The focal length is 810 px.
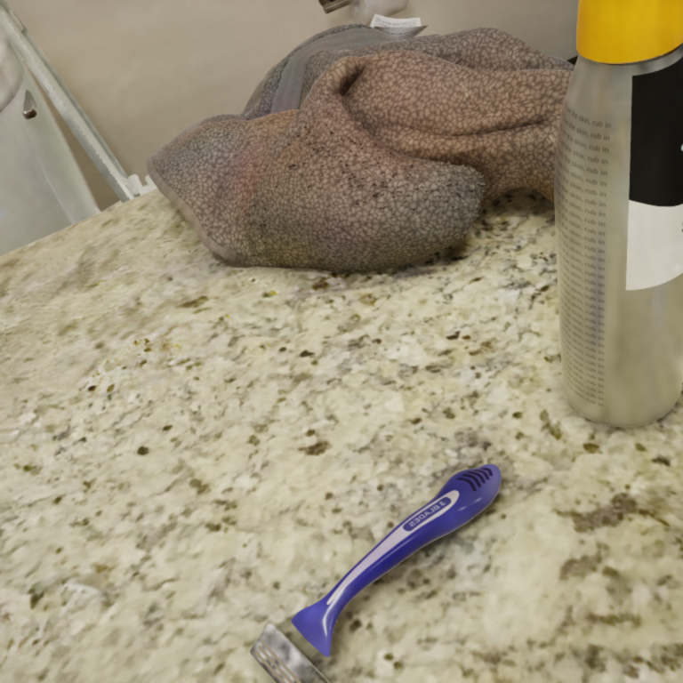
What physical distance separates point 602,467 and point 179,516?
7.59 inches

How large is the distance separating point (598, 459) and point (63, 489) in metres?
0.258

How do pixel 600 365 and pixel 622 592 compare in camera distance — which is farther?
pixel 600 365

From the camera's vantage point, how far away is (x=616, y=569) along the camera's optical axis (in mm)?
312

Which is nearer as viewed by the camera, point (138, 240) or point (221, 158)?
point (221, 158)

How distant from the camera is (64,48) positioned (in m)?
1.575

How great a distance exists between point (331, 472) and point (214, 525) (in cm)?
5.8

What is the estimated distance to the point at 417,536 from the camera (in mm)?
318

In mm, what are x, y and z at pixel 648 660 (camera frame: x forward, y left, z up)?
(286, -109, -113)

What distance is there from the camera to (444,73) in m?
0.442

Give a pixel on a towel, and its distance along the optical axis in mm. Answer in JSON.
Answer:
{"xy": [303, 174], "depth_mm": 450}

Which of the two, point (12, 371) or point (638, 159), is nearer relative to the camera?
point (638, 159)

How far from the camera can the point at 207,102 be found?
5.783 ft

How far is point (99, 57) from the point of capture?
1.612 metres

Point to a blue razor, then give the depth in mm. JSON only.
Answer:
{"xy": [414, 528], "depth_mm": 320}

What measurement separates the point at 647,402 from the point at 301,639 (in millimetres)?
176

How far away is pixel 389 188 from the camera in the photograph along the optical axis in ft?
1.413

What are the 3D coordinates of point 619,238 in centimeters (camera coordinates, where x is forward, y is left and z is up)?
(28.6, -9.9, 3.7)

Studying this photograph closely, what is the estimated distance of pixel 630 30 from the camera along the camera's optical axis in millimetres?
244
